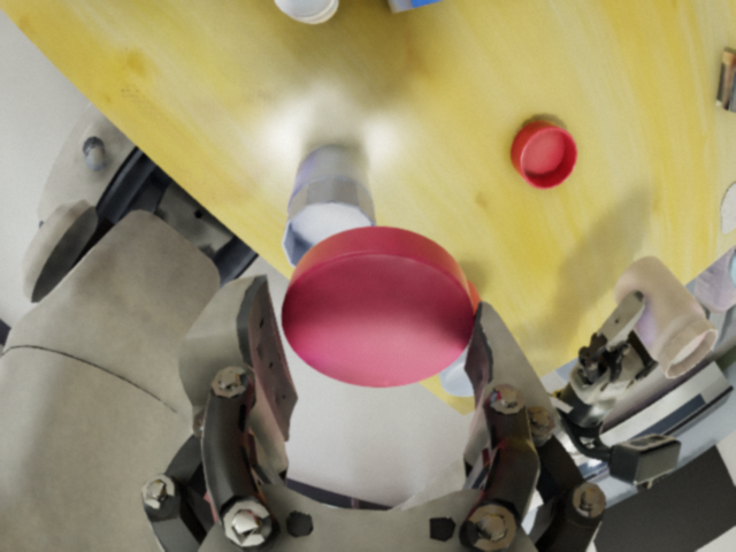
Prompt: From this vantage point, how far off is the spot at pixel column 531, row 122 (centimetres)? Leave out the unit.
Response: 24.0

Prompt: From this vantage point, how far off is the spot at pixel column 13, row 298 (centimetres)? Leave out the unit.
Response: 108.6

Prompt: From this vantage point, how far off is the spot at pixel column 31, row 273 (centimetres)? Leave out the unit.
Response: 25.2

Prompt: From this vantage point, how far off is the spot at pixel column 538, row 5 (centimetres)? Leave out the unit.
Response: 18.4

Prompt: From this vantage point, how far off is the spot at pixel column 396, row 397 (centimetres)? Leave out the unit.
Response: 165.0

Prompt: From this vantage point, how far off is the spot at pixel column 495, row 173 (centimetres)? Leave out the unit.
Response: 26.9

